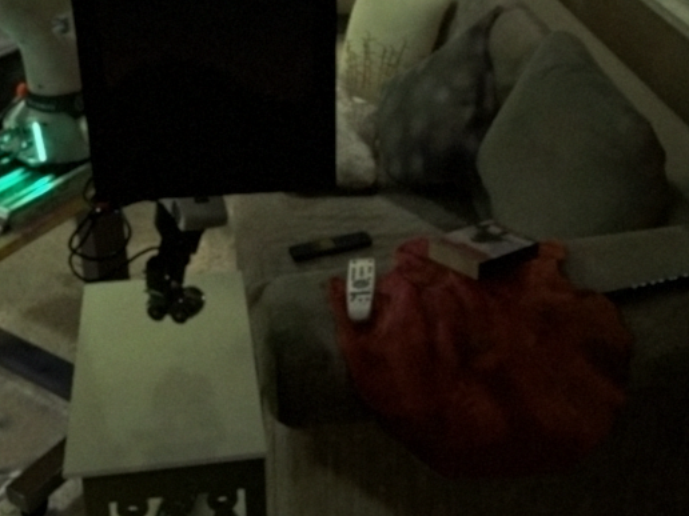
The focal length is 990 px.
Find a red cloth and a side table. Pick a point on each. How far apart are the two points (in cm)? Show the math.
Red cloth: at (514, 382), depth: about 156.1 cm
Side table: at (172, 398), depth: about 137.1 cm
Offset across the image: about 51.7 cm
Depth offset = 156.1 - 137.1 = 19.0 cm
Straight-line distance = sqrt(offset across the image^2 + depth offset^2) = sqrt(51.7^2 + 19.0^2) = 55.1 cm
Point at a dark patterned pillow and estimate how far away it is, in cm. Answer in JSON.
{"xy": [455, 123], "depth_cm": 244.2}
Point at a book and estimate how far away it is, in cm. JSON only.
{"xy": [464, 256], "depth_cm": 161.8}
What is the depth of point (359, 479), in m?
1.909
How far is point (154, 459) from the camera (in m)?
1.267
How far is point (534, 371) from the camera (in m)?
1.574
